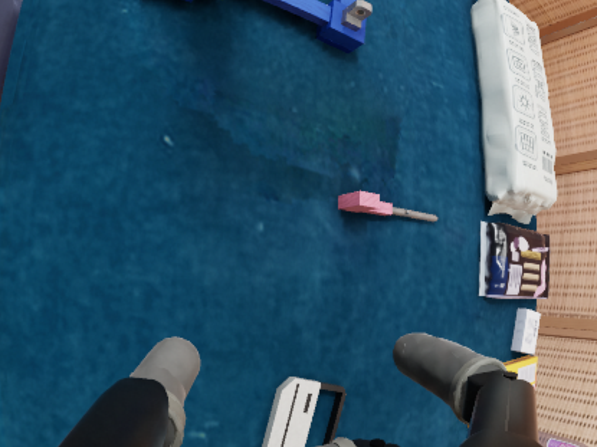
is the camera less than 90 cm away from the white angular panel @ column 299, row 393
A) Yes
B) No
A
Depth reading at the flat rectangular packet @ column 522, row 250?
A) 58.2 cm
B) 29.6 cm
A
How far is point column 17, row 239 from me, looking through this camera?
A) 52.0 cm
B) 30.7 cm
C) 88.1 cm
B
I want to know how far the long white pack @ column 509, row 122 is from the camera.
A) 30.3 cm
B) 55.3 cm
B
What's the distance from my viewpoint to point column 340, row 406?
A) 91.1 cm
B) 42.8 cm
B
